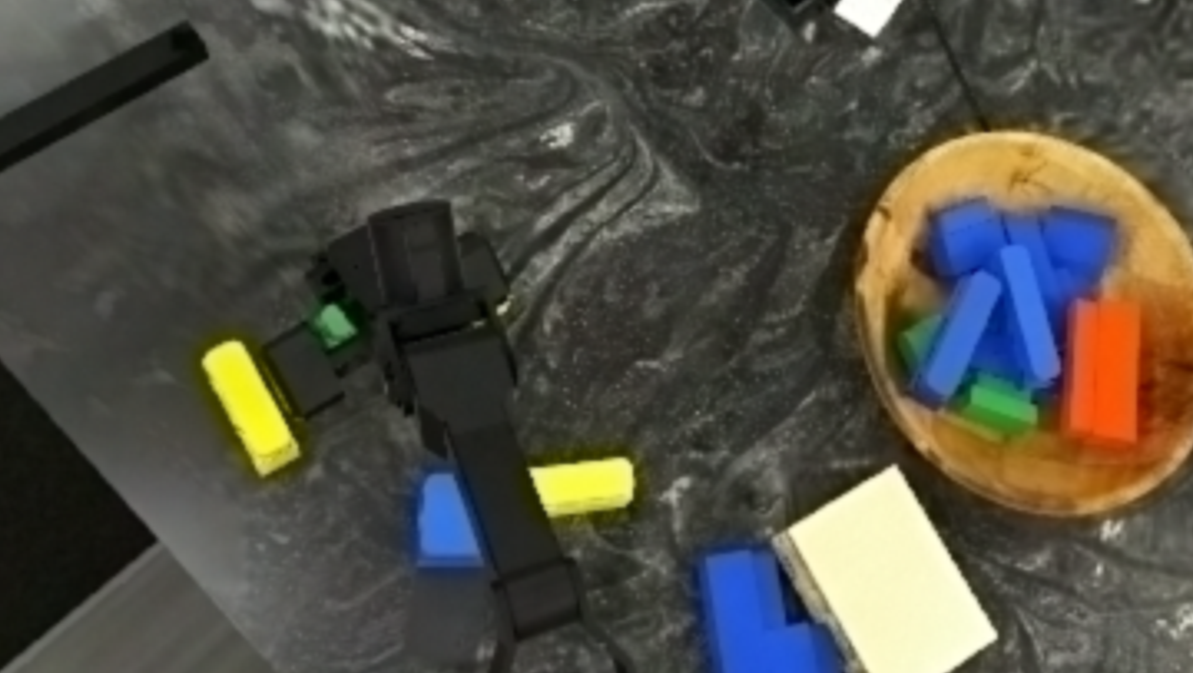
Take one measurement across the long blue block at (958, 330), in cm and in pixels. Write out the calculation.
True span: about 13.1 cm
Endpoints: (924, 404), (986, 272)
Apparent span = sqrt((986 - 924)^2 + (404 - 272)^2) = 146 px
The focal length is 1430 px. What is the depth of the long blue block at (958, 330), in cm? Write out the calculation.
Depth = focal length * true span / apparent span = 1430 * 13.1 / 146 = 128.3 cm
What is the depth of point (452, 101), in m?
1.283
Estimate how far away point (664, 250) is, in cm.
128.3
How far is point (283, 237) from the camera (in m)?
1.194
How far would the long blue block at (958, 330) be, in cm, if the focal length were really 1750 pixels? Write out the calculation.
Depth = focal length * true span / apparent span = 1750 * 13.1 / 146 = 157.0 cm
